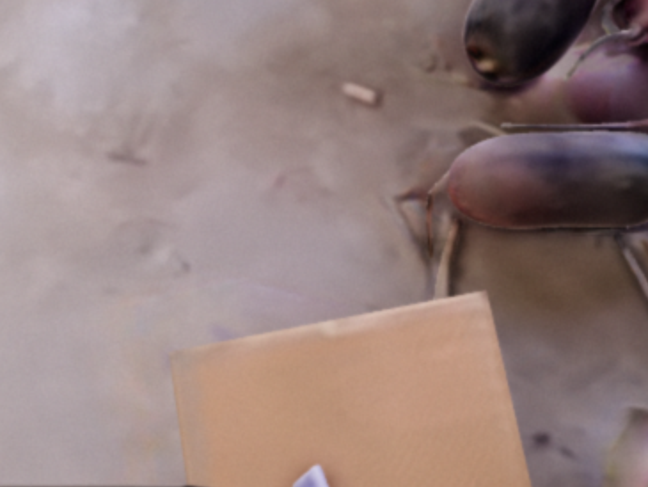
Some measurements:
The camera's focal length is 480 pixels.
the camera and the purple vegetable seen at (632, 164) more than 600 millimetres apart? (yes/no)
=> No
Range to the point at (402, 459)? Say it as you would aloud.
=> One hundred sixty-six millimetres
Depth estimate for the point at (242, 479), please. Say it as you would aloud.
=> One hundred eighty millimetres
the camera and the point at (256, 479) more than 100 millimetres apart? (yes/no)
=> Yes
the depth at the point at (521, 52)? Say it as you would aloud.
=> Three hundred forty millimetres
